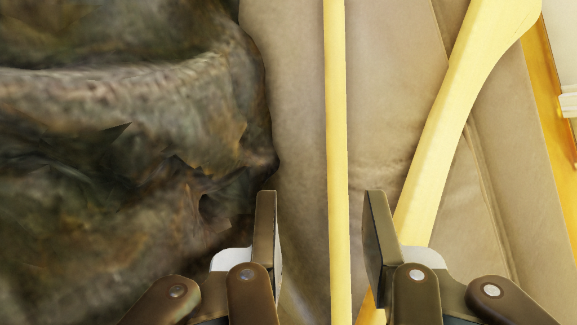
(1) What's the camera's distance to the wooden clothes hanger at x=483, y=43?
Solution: 23.9 cm
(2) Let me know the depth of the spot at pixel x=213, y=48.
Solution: 18.8 cm
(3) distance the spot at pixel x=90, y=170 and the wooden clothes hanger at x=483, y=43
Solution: 19.8 cm
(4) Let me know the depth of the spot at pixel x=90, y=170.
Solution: 16.7 cm
